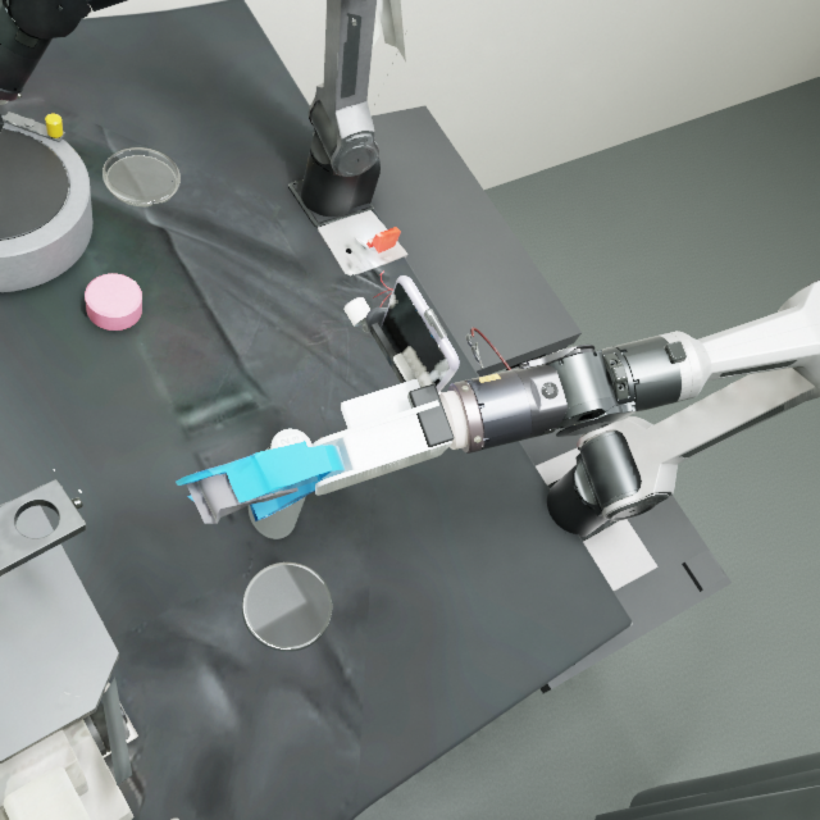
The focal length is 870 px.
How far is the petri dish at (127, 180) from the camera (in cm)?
108.2
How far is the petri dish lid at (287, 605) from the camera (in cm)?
89.9
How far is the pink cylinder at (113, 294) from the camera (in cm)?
102.5
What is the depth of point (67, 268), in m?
1.02
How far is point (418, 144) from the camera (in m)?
1.30
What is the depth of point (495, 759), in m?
1.60
